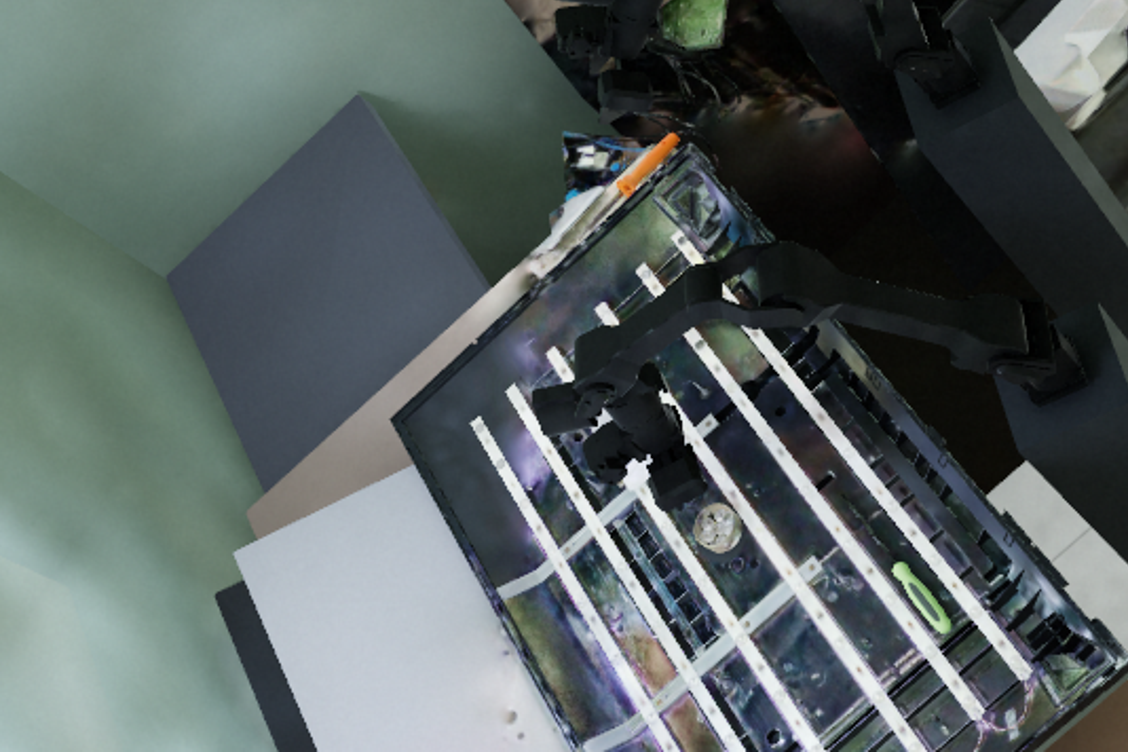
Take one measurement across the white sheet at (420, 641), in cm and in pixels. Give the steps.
Actual span ≈ 26.3 cm
Endpoints: (298, 701), (491, 607)
Span in pixels = √((491 − 298)² + (701 − 607)²) = 215 px
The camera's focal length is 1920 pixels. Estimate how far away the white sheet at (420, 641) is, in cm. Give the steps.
Distance from the camera = focal length × actual span ÷ span in pixels = 1920 × 26.3 ÷ 215 = 234.9 cm
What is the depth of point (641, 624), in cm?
230.5
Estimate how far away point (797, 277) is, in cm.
195.9
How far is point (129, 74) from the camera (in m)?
3.166
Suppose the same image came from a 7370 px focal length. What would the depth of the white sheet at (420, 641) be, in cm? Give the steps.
Distance from the camera = focal length × actual span ÷ span in pixels = 7370 × 26.3 ÷ 215 = 901.5 cm
